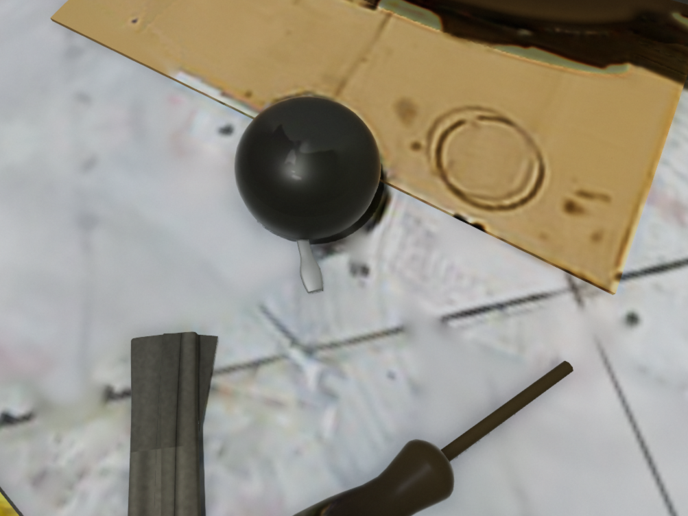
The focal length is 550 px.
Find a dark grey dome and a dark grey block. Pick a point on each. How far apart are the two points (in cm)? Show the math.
Dark grey dome: pixel (319, 164), depth ≈ 26.9 cm
Dark grey block: pixel (173, 365), depth ≈ 25.7 cm
Gap in the image plane ≈ 11.7 cm
Depth gap = 26.9 - 25.7 = 1.2 cm
Distance = sqrt(gap in the image plane^2 + depth gap^2) = sqrt(11.7^2 + 1.2^2) = 11.8 cm
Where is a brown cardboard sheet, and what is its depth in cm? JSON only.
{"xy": [568, 125], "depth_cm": 32.1}
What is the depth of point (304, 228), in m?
0.28
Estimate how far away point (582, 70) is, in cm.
33.7
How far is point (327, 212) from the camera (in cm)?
27.0
